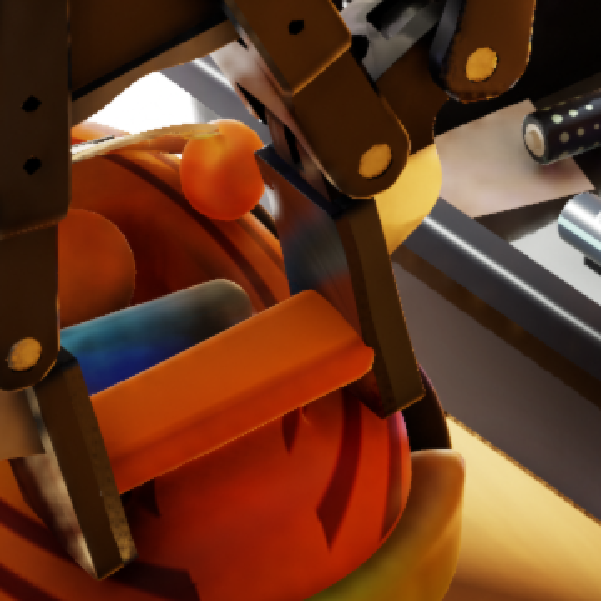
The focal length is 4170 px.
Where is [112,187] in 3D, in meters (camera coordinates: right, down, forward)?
(-0.028, -0.017, 0.632)

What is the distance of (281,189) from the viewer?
583 mm

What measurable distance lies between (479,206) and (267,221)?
14.3cm

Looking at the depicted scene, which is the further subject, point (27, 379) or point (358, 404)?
point (358, 404)

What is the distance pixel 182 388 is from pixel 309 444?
22 millimetres

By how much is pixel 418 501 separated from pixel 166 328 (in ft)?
0.15

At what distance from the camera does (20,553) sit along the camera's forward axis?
589mm

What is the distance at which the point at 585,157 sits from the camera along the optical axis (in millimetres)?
800

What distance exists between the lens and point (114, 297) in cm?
62.0

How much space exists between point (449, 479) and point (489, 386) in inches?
4.46

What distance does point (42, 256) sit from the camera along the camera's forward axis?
21.37 inches

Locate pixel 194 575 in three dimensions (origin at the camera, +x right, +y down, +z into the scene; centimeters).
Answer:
(-1.5, 3.8, 58.3)

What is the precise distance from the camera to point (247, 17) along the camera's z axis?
0.54 metres

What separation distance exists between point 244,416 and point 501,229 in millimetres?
209

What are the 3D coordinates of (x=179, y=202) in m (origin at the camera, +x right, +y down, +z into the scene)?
(-0.018, -0.015, 0.630)

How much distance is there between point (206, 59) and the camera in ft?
2.44

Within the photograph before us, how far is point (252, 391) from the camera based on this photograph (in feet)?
1.90

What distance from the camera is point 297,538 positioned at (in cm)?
58.7

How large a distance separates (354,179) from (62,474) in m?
0.06
